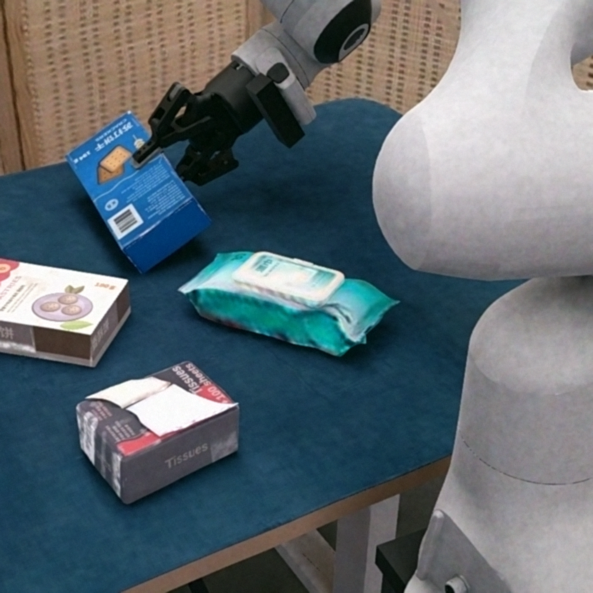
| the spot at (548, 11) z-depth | 61.8 centimeters |
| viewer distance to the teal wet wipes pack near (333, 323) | 105.8 centimeters |
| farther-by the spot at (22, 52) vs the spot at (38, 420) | 71.1 centimeters |
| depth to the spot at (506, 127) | 59.2 centimeters |
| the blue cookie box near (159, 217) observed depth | 116.7 centimeters |
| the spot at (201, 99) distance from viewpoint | 123.2 centimeters |
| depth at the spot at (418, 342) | 109.9 centimeters |
